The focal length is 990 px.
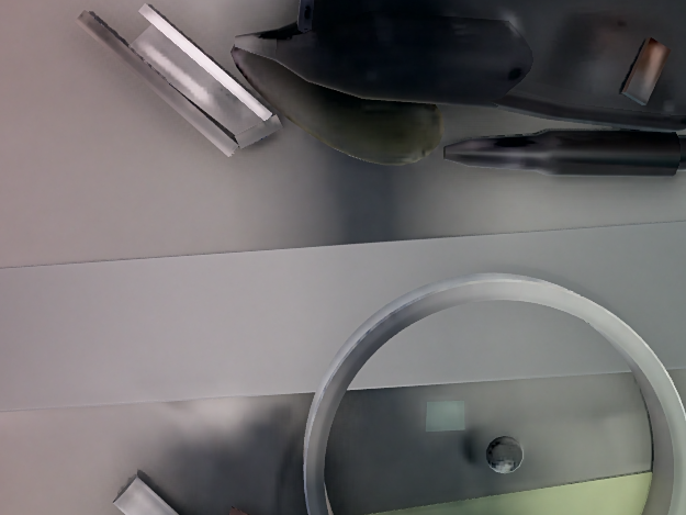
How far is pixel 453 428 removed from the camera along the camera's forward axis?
0.236 metres

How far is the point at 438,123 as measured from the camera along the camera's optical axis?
0.229 m

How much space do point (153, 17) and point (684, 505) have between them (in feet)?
0.528

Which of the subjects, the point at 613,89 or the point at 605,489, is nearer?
the point at 613,89

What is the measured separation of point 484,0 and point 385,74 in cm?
2.7

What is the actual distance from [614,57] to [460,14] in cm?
3.5

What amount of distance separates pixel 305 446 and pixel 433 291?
0.044 meters

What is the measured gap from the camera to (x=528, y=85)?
0.706 ft

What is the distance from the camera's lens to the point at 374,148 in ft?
0.747

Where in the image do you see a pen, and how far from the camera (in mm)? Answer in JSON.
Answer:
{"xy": [649, 152], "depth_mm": 224}

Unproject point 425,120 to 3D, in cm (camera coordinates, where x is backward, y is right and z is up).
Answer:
(-22.8, 1.9, 3.2)

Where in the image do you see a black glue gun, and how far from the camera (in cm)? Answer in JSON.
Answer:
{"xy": [431, 37], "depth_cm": 21.0}

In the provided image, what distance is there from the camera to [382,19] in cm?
21.1

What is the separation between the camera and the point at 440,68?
211 millimetres

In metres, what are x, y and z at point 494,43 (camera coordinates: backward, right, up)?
(-0.211, 0.032, 0.045)

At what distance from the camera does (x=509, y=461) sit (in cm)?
23.5

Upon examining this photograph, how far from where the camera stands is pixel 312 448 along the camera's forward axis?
0.221m

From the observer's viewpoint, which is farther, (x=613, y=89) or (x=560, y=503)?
(x=560, y=503)
